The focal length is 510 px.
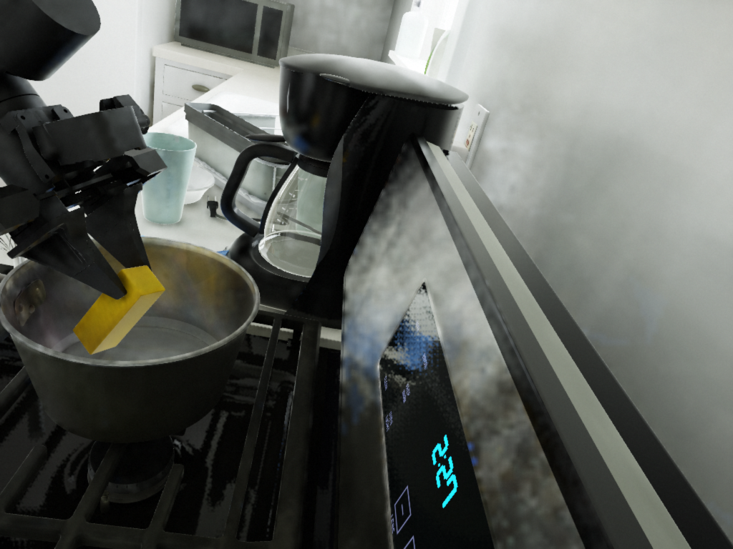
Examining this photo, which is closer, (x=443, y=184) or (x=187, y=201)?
(x=443, y=184)

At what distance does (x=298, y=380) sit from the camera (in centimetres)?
50.8

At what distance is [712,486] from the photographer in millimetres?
247

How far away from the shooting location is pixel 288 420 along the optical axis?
0.519m

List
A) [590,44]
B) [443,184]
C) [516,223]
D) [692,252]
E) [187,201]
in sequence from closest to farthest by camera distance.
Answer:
[692,252]
[443,184]
[590,44]
[516,223]
[187,201]

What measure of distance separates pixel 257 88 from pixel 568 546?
208.9 centimetres

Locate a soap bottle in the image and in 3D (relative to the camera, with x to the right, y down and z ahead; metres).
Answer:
(416,18), at (0.154, -0.780, 1.546)

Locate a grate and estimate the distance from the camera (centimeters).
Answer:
(300, 420), 46.2 centimeters

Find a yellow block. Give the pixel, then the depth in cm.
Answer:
(110, 312), 40.8 cm

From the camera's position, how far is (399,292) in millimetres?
340

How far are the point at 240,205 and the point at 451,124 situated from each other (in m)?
0.503

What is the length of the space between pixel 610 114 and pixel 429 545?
0.357m

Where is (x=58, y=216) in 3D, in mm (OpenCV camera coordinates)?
(-209, -39, 344)

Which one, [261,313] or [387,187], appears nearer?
[387,187]

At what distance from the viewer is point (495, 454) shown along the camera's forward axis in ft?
0.549

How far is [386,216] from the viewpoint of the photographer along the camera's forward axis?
1.527ft

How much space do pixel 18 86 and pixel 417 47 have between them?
55.35 inches

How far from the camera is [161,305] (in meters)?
0.514

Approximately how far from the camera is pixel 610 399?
0.620ft

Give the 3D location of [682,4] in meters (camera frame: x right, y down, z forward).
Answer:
(0.213, -0.182, 0.342)
